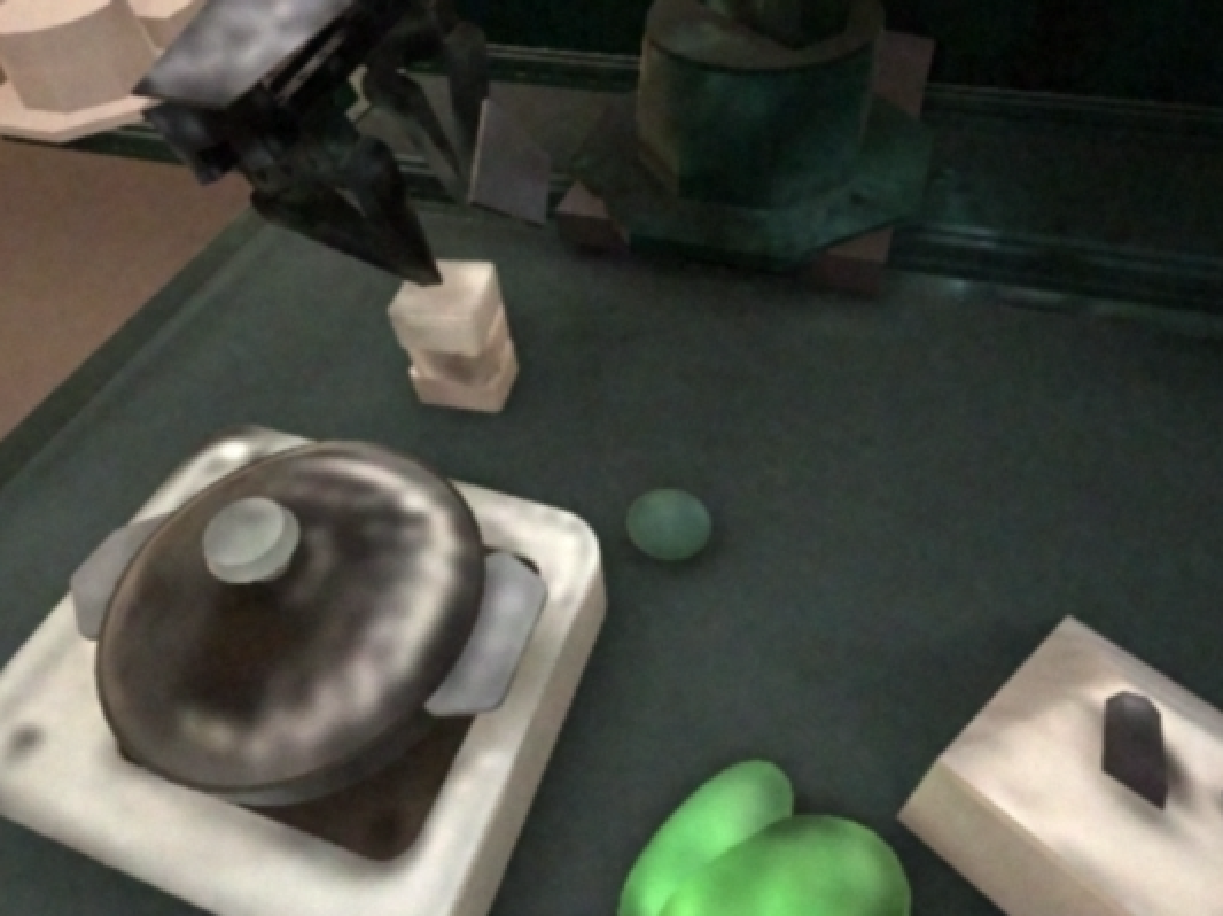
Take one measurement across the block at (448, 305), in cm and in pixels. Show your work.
Actual size ≈ 4.8 cm
Edge pixels: (390, 303), (497, 308)
Size in the image = √((497 - 390)² + (308 - 303)²) = 107 px
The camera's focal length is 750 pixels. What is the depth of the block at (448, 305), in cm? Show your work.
Distance from the camera = focal length · actual size / size in the image = 750 · 4.8 / 107 = 33.6 cm
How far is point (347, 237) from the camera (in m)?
0.278
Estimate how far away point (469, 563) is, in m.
0.229
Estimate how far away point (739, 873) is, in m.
0.217
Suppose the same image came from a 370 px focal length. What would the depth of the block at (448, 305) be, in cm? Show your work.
Distance from the camera = focal length · actual size / size in the image = 370 · 4.8 / 107 = 16.6 cm
